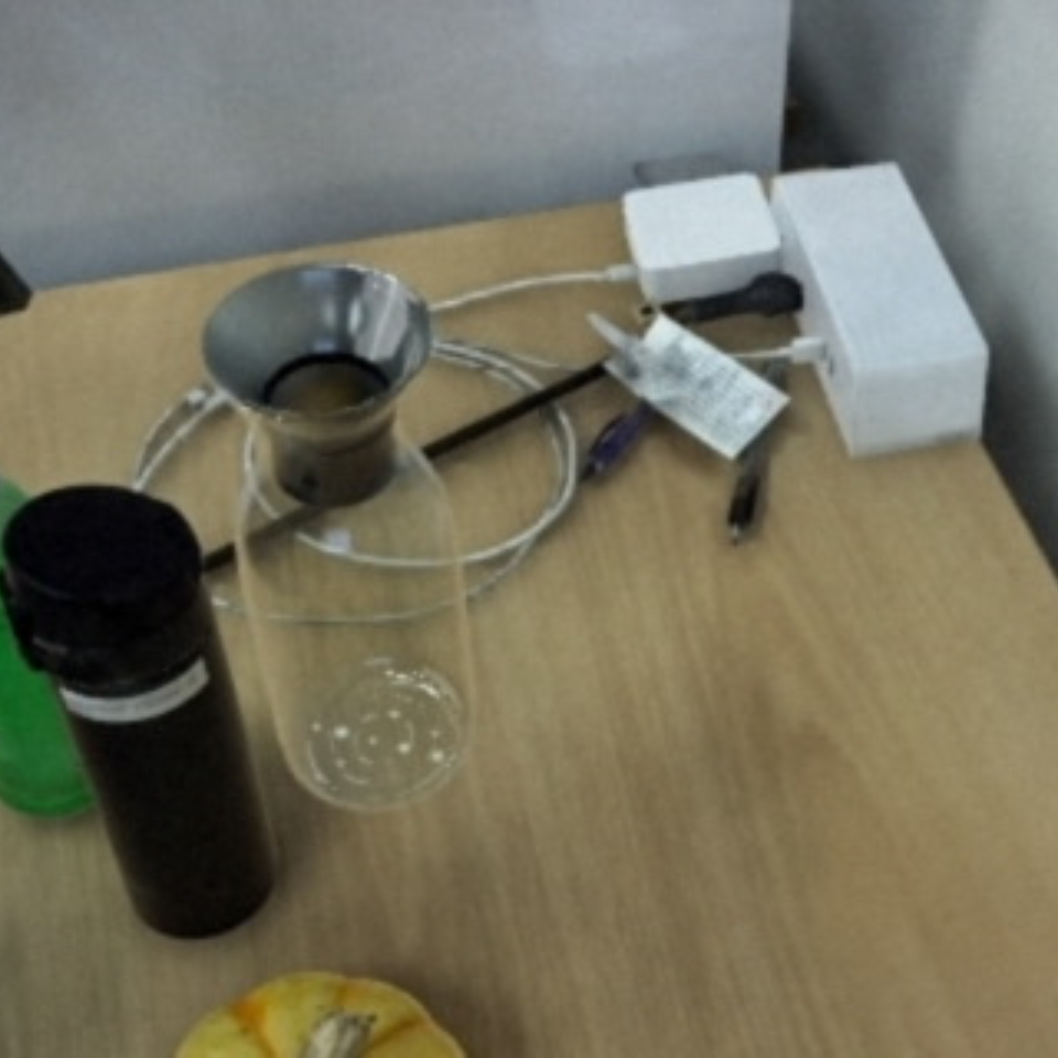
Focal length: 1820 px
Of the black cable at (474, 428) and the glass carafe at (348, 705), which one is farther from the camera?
the black cable
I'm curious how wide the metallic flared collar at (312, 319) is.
8.2 centimetres
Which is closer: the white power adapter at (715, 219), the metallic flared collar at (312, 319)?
the metallic flared collar
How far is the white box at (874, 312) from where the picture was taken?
97.9 centimetres
